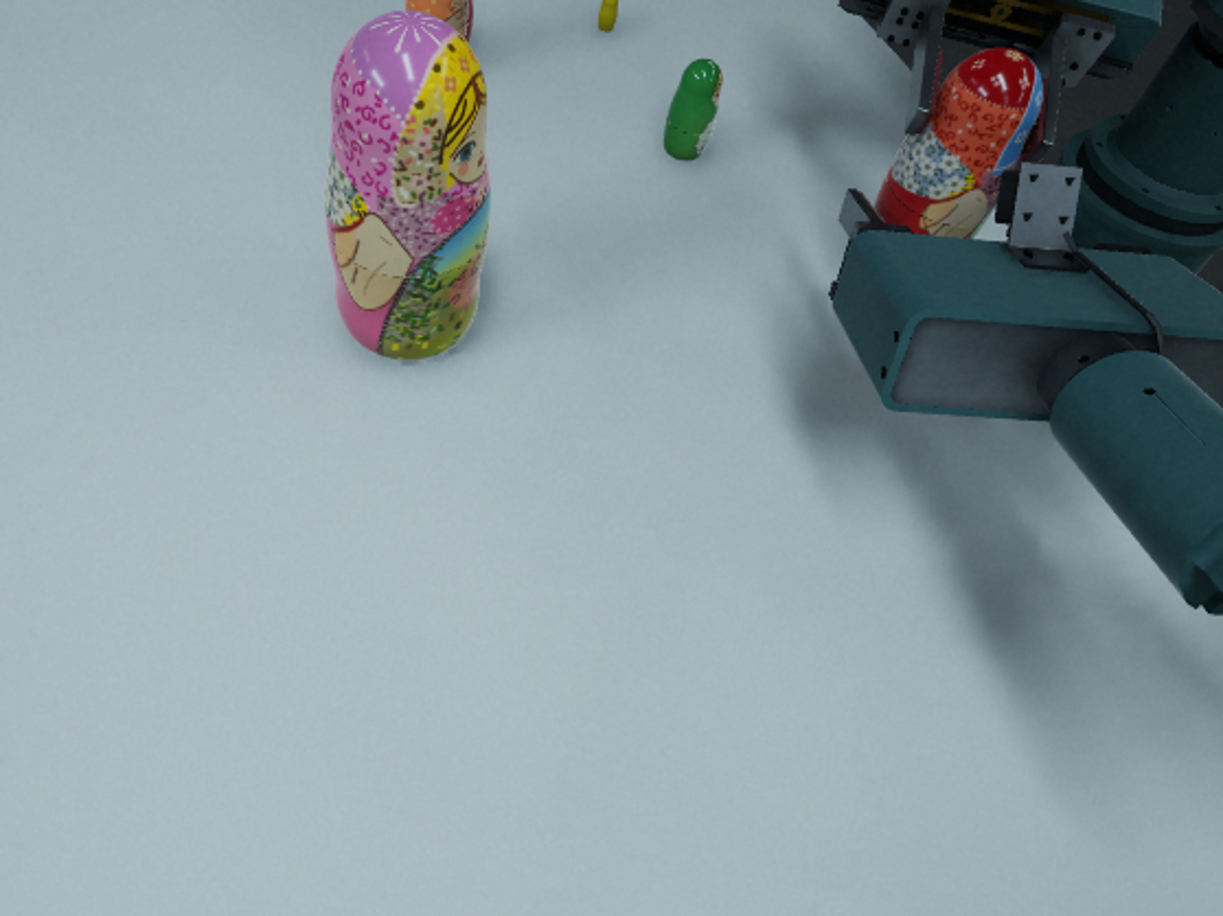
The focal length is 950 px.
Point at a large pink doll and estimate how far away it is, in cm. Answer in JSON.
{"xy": [397, 187], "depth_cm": 40.3}
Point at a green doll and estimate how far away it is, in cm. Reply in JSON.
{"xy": [695, 95], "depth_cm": 59.2}
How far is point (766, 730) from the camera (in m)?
0.398
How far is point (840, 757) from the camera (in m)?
0.396
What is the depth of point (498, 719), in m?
0.386
